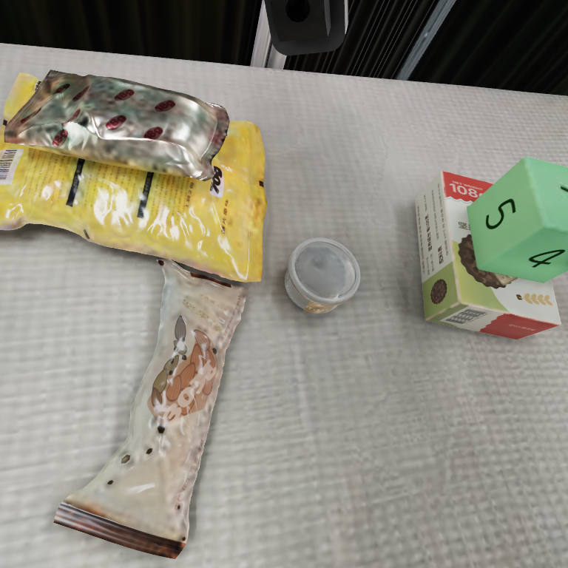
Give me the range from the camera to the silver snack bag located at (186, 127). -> 28.1cm
